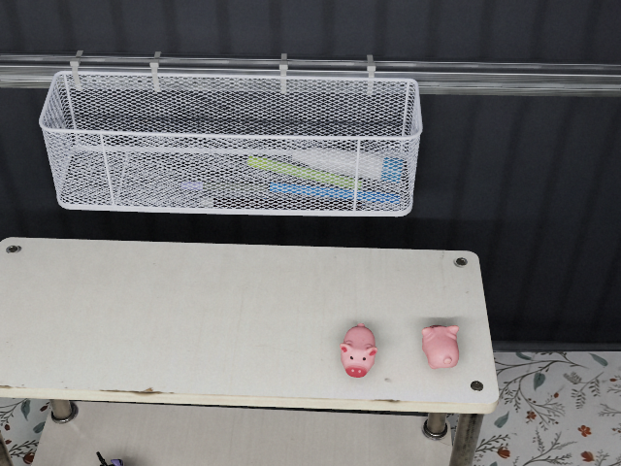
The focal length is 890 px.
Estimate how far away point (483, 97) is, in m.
1.01
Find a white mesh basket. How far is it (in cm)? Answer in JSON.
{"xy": [417, 118], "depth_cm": 93.0}
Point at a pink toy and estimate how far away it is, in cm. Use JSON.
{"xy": [436, 336], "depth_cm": 79.6}
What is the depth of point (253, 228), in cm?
116.7
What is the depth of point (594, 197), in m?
1.12
